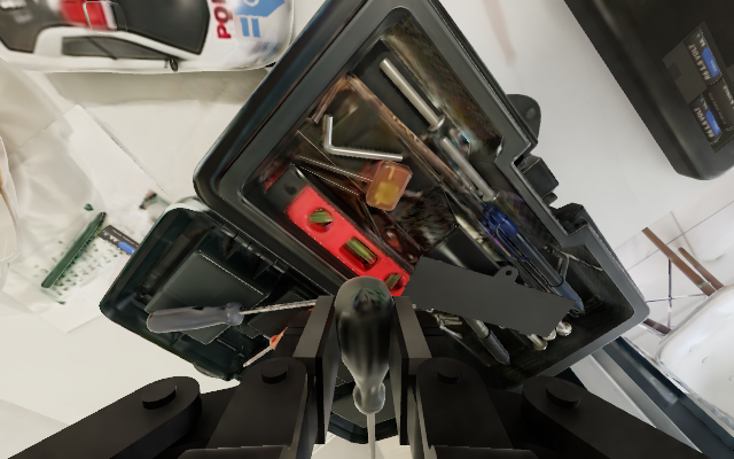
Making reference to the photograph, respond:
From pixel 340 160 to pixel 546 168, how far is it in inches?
5.37

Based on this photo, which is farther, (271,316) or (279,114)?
(271,316)

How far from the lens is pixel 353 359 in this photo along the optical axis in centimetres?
9.4

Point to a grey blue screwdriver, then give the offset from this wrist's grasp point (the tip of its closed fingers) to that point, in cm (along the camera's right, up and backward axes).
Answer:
[234,311], offset (-9.7, -2.7, -12.6)

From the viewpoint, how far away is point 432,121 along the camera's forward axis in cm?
17.8

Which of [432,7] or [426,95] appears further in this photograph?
[426,95]

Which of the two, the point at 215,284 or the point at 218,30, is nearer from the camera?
the point at 218,30

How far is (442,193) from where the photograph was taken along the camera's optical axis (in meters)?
0.186

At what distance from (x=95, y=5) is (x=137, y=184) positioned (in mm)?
149

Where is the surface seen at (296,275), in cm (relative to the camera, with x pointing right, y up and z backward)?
(-4.9, -3.2, -21.0)

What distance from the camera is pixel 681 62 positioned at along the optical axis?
22.9 cm

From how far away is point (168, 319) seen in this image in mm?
231

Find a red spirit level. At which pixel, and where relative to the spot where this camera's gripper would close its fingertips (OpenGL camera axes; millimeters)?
(309, 205), offset (-35, 48, -91)

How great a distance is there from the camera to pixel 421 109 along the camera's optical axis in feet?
0.576

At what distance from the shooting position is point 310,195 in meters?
0.184

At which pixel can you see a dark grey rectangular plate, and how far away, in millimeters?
(521, 304), 186 millimeters

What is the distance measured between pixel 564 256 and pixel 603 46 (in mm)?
165

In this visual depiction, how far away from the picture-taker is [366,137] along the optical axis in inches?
7.06

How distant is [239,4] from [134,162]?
166mm

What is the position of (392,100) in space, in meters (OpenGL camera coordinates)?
(0.015, 0.076, -0.179)

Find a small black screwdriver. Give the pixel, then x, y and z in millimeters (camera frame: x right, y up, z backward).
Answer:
(354, 339), at (-3, -32, -87)

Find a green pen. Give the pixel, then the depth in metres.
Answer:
(56, 270), 0.292 metres
